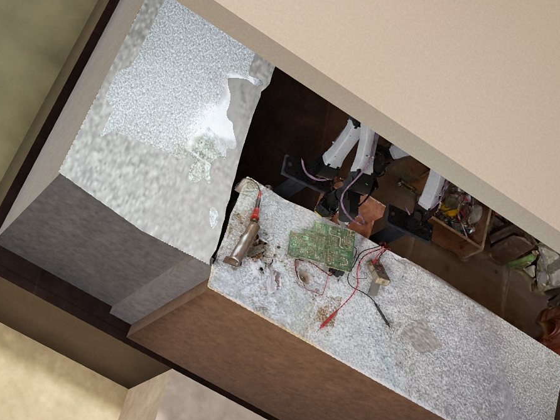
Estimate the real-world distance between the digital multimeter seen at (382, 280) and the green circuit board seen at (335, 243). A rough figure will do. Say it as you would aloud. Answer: Twenty-one centimetres.
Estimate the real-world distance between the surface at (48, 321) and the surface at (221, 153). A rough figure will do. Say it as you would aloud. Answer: One hundred six centimetres.
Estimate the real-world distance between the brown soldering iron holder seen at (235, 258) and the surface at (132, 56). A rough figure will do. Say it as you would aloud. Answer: Eighty centimetres.
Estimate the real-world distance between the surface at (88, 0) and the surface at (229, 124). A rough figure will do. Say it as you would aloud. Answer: One hundred sixty-four centimetres.
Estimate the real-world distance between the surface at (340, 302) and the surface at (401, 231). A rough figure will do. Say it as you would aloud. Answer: Forty-six centimetres.
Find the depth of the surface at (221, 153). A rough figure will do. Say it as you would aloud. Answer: Three hundred seventy-five centimetres.
